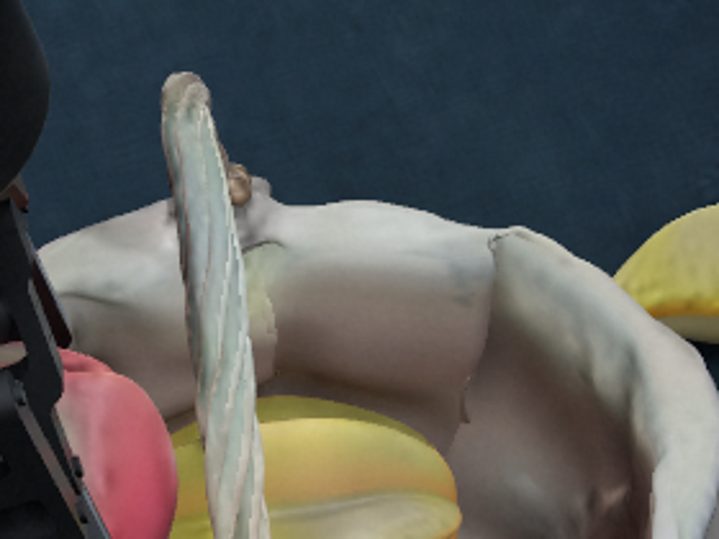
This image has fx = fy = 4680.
Is pixel 458,150 in front of pixel 350,265, as seen from the camera?
[A] No [B] Yes
[A]
Can you tell how far pixel 414,296 is from the camera?
[A] 68 centimeters [B] 117 centimeters [C] 348 centimeters [D] 202 centimeters
[B]
What distance is there between pixel 201,70 and pixel 412,106?
[A] 6 centimeters [B] 11 centimeters [C] 4 centimeters [D] 19 centimeters
[A]
What is the distance between the camera and pixel 412,106?
[A] 209 centimeters [B] 321 centimeters [C] 136 centimeters
[C]
Estimate the camera's range to pixel 460,157.
[A] 135 centimeters [B] 63 centimeters
[A]
What's the camera's distance to pixel 201,70?
[A] 38 centimeters [B] 73 centimeters [C] 137 centimeters
[C]
Depth reading at pixel 245,6?
[A] 65 centimeters [B] 139 centimeters
[B]
What is the true 3D distance from pixel 414,296 to pixel 245,6?
[A] 14 centimeters [B] 24 centimeters
[B]
